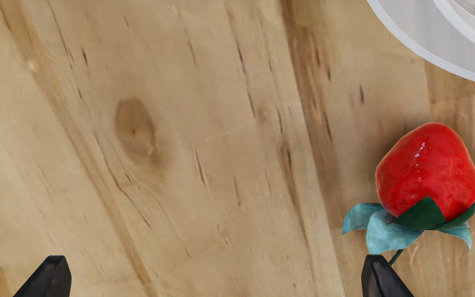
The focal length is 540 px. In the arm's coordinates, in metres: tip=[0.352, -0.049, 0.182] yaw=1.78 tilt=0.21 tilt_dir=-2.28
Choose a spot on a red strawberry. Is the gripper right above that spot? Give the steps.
Red strawberry: pixel (436, 185)
Going straight down, the gripper lands at: (253, 108)
Error right in the image ≈ 0.063 m
Error up in the image ≈ -0.008 m
Image right, in the arm's axes = (cos(yaw), sin(yaw)) = (cos(1.78), sin(1.78)) = (-0.208, 0.978)
Image up, in the arm's axes = (-sin(yaw), cos(yaw)) = (-0.978, -0.208)
Move = error right * image right + error up * image up = 0.063 * (-0.208, 0.978) + (-0.008) * (-0.978, -0.208) = (-0.005, 0.063) m
Target = tip + move = (0.352, -0.049) + (-0.005, 0.063) = (0.347, 0.014) m
Length of the move = sqrt((-0.005)^2 + 0.063^2) = 0.063 m
Lined up (within 0.02 m)? 0.063 >= 0.02, so no
